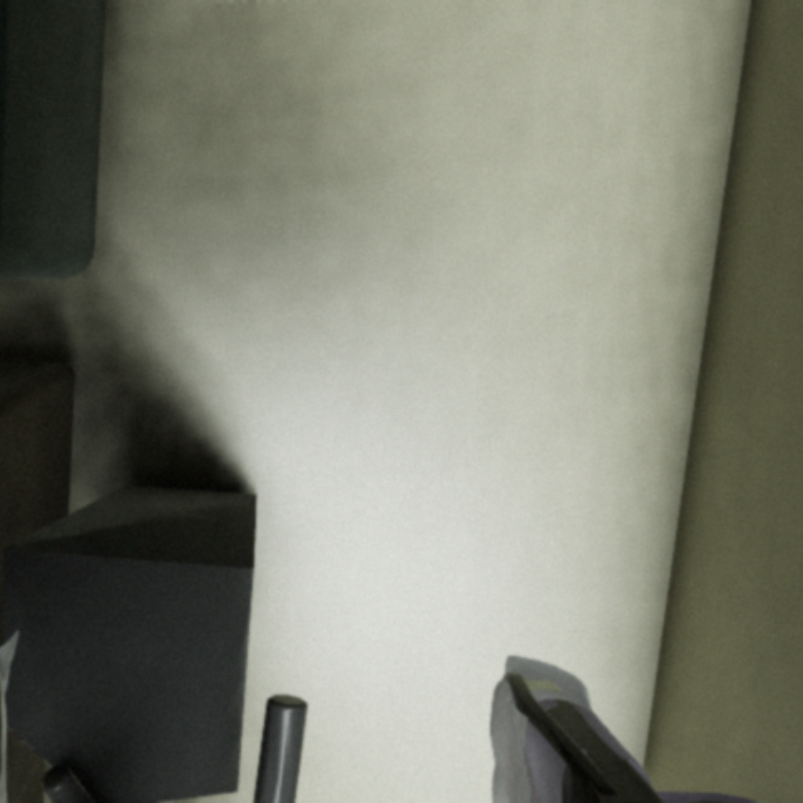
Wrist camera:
Looking down the gripper's axis, the fingertips are behind point (251, 44) by 16.2 cm.
The lateral shift required before the jaws line up with point (99, 547) is 3.3 cm to the left.
Depth-wise, along the approach, point (99, 547) lies in front of the fingers by 5.1 cm.
You point straight at point (251, 44) after moving 0.8 cm to the left and 15.1 cm up.
The depth at point (273, 404) is 30.4 cm.
